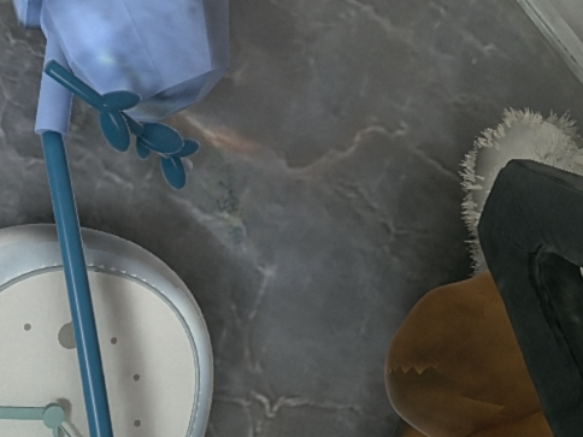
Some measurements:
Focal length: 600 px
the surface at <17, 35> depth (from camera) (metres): 0.192
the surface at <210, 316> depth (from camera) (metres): 0.238
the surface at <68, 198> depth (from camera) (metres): 0.163
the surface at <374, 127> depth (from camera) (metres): 0.270
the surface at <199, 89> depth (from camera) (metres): 0.174
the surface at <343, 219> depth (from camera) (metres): 0.265
